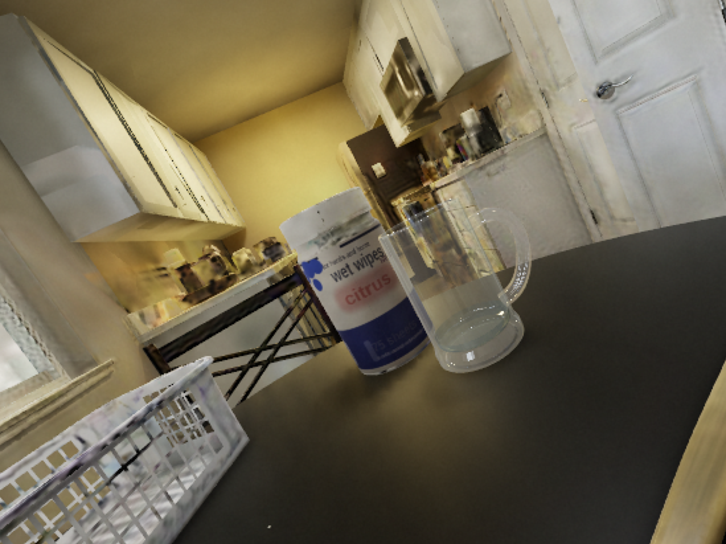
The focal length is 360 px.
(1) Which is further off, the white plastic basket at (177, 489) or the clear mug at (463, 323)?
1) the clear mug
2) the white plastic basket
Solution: 2) the white plastic basket
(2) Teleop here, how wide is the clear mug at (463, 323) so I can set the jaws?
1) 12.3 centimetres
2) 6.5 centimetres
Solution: 1) 12.3 centimetres
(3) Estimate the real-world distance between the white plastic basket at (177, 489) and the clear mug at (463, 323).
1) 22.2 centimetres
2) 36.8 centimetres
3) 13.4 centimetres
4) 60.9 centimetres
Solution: 2) 36.8 centimetres
